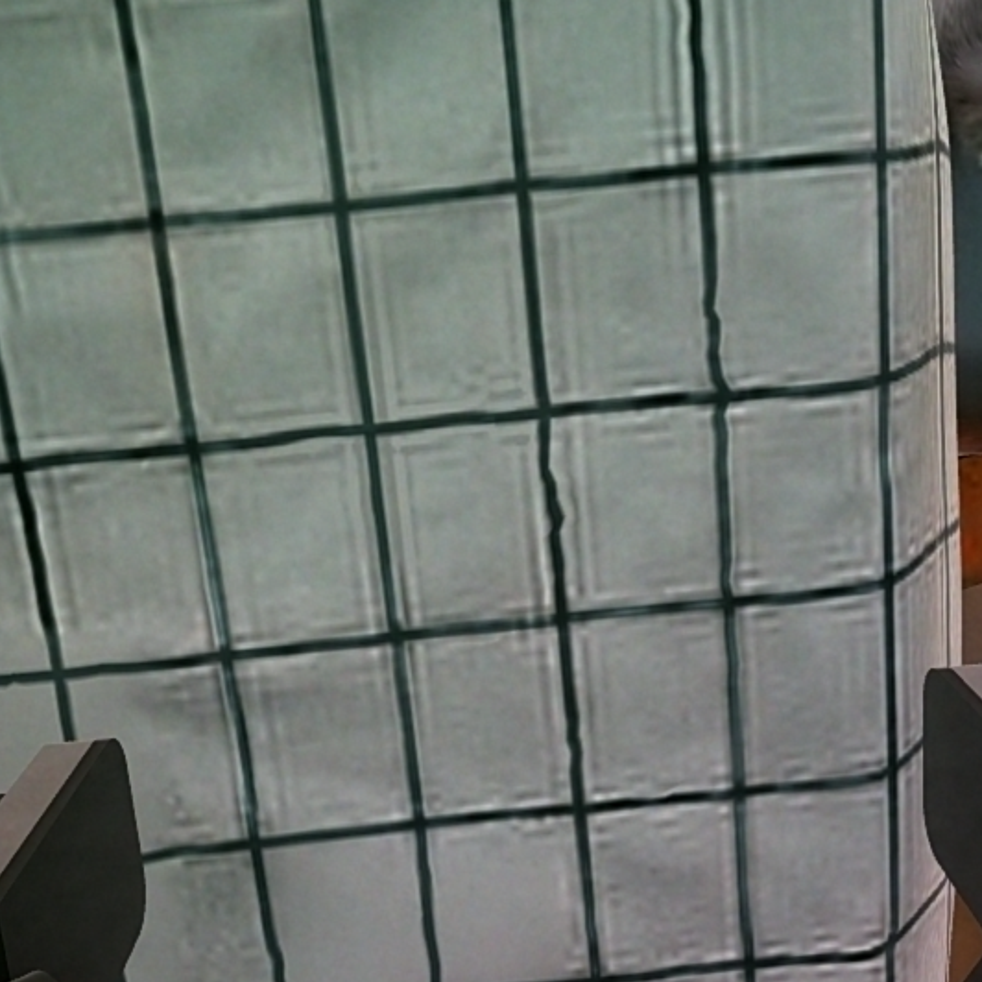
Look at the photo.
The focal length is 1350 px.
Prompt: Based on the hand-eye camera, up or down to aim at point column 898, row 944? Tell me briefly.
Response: Direction: down.

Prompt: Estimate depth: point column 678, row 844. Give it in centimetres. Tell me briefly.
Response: Estimated at 32.3cm.

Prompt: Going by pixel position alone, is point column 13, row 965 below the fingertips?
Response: Yes.

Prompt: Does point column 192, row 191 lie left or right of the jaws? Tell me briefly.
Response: Left, judging by the image.

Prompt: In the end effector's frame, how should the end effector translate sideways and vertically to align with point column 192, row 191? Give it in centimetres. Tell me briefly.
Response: You'd move 6.4cm to the left and 6.2cm up.

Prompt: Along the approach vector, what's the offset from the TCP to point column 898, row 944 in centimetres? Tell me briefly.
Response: About 15.5cm along the axis.

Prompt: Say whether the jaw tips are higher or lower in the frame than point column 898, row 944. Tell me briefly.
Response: The jaw tips are higher in the frame.

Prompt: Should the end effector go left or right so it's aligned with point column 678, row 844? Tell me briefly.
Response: Right.

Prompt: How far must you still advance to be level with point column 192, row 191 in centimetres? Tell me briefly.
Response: About 15.3cm, forward only.

